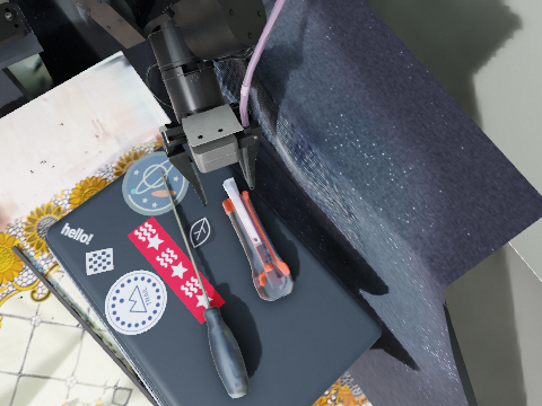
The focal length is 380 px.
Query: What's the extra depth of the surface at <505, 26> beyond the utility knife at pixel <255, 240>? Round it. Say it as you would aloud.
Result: sixty-eight centimetres
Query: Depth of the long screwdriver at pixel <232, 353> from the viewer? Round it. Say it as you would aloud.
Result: forty-two centimetres
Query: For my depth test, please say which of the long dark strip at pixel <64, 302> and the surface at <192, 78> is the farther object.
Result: the long dark strip at pixel <64, 302>
